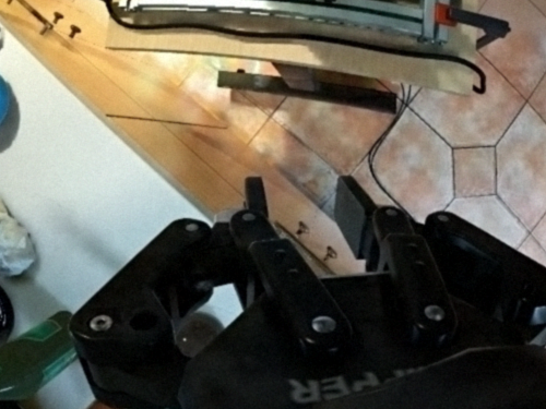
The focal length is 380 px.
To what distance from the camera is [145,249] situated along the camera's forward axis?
104mm

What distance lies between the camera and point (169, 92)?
1113 mm

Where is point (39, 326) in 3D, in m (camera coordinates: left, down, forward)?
(0.351, 0.194, 0.491)

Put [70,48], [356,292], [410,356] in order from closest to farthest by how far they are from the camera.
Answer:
1. [410,356]
2. [356,292]
3. [70,48]

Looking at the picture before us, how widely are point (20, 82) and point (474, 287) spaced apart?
0.67 metres

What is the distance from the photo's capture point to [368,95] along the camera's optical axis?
48.15 inches

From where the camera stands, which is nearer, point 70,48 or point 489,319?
point 489,319

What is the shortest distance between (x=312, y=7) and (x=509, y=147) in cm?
115.1

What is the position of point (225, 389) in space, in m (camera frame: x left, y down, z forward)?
(0.008, 0.035, 0.066)

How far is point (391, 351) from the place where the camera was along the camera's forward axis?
0.249 ft

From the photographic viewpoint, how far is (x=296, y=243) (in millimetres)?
634

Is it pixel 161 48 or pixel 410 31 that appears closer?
pixel 410 31

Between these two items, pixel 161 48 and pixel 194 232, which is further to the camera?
pixel 161 48

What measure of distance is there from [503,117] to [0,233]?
1.57 metres

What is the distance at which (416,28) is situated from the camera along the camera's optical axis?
0.49 metres

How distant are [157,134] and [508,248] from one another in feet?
2.13

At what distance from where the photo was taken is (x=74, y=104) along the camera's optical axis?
503 millimetres

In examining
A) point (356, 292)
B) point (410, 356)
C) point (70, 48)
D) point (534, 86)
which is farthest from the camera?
point (534, 86)

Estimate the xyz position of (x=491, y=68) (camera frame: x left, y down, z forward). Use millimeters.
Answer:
(-847, -498, 1239)

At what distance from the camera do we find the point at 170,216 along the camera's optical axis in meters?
0.51

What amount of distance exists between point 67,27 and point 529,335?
3.691 ft

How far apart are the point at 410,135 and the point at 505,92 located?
0.44 m

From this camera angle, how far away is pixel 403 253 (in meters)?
0.10
